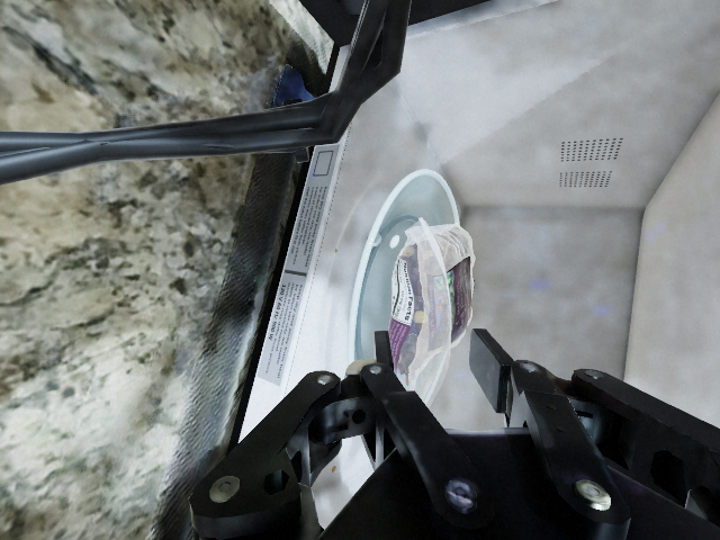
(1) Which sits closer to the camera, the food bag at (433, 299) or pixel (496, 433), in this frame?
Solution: Pixel (496, 433).
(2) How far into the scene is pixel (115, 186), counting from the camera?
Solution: ~162 mm.
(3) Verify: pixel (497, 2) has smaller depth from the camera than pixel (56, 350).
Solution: No.
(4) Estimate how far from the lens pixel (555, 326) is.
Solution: ~389 mm.
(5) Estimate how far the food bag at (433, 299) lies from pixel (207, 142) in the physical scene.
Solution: ~179 mm.
